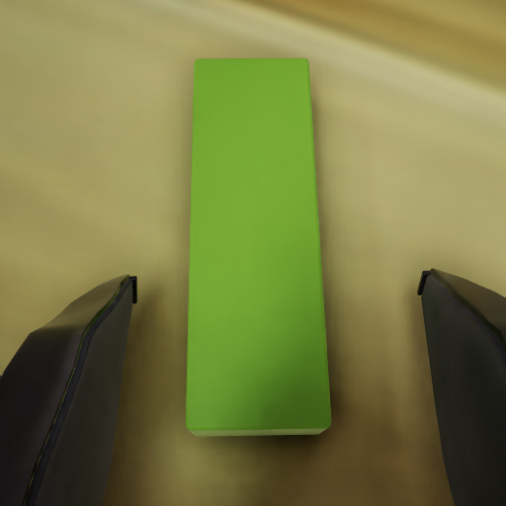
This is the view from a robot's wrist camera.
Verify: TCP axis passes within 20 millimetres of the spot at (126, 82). No.
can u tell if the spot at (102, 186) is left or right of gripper That's left.
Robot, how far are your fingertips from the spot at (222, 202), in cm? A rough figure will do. My estimate: 2 centimetres.
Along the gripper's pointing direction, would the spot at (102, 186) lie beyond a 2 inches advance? No.
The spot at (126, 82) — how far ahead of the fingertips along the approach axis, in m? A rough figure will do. The spot at (126, 82) is 0.05 metres ahead.
